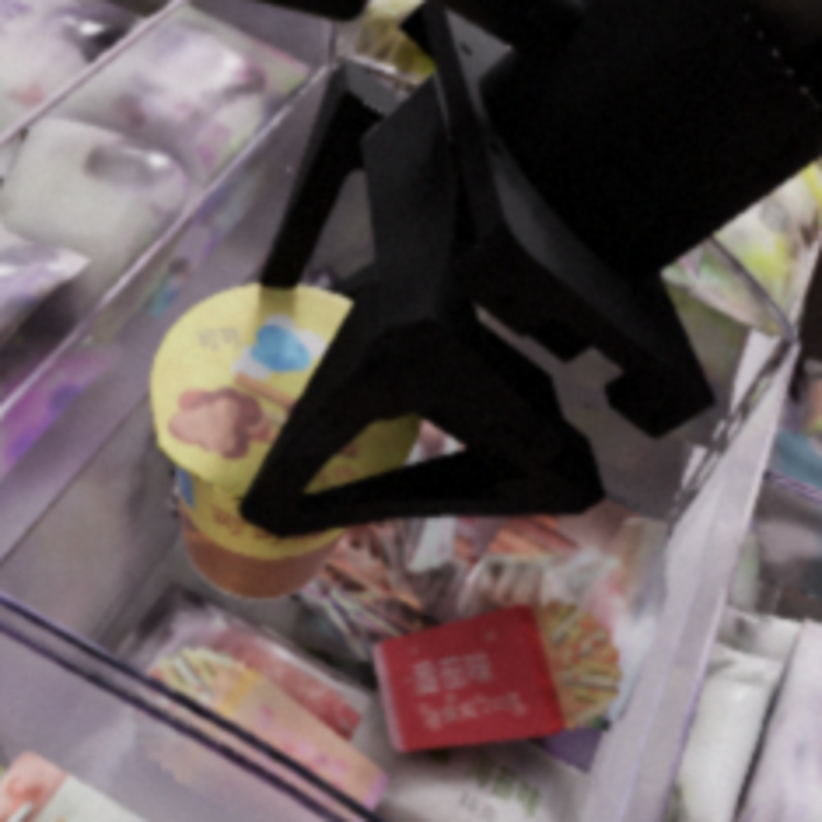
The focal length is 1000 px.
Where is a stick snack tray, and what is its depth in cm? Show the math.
Location: (536, 666)
Opposite edges: (381, 700), (618, 653)
Span in the image = √((618 - 381)² + (700 - 653)²) = 242 px
True span ≈ 11.2 cm
Depth = focal length · true span / span in the image = 1000 · 11.2 / 242 = 46.3 cm
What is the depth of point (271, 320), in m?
0.269
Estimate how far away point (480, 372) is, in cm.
17.7
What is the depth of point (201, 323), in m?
0.264
